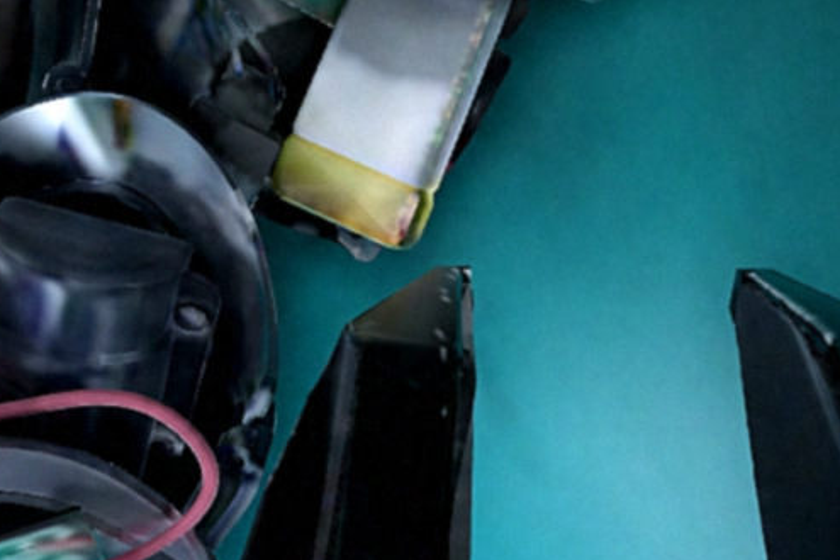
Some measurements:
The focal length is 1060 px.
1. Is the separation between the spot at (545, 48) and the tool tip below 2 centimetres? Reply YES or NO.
NO.
